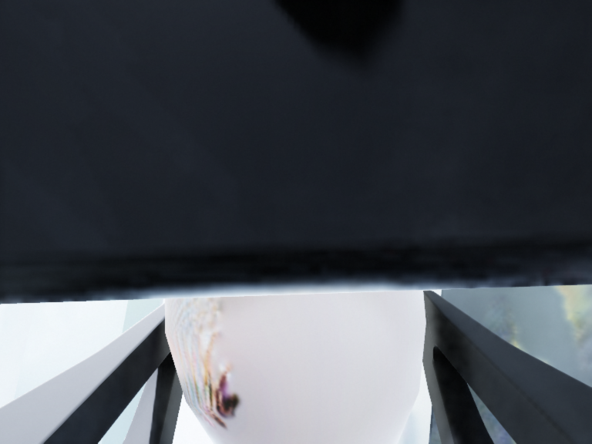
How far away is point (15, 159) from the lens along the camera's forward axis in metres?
0.02

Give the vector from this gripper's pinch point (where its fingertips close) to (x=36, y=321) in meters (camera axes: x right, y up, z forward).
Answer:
(-0.116, -0.019, 0.065)

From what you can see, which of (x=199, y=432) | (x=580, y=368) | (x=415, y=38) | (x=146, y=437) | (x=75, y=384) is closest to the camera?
(x=415, y=38)

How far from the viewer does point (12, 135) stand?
0.02 m

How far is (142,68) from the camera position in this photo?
0.68 inches

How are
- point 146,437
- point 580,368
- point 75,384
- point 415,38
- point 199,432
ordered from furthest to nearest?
point 199,432
point 580,368
point 146,437
point 75,384
point 415,38

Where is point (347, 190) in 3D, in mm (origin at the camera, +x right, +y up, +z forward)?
(2, 1, 18)

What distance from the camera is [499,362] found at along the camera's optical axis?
7.2cm

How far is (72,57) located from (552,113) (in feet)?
0.07

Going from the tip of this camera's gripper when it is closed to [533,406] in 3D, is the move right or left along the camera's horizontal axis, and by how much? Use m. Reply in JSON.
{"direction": "right", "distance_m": 0.033}

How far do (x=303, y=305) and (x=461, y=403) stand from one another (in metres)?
0.05

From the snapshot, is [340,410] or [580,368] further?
[580,368]

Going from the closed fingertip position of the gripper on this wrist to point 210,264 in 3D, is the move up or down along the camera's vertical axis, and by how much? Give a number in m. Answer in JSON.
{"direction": "up", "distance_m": 0.023}

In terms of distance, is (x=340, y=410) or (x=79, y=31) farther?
(x=340, y=410)

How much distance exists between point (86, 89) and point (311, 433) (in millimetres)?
80

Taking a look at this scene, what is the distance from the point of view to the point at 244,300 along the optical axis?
0.260ft

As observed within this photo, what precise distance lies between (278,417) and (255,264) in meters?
0.07

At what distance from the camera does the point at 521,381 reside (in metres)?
0.07

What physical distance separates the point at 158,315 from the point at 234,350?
27 millimetres

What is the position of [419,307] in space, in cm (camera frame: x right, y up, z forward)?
(2.8, -1.9, 9.2)

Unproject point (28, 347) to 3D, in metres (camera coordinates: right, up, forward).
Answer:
(-0.117, -0.055, 0.179)

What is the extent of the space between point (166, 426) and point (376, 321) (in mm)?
58

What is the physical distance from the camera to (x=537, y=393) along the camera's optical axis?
0.205ft

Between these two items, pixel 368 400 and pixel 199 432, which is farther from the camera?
pixel 199 432

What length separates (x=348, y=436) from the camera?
3.23 inches

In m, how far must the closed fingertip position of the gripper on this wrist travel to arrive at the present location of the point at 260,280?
0.10

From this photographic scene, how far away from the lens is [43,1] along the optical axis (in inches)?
0.66
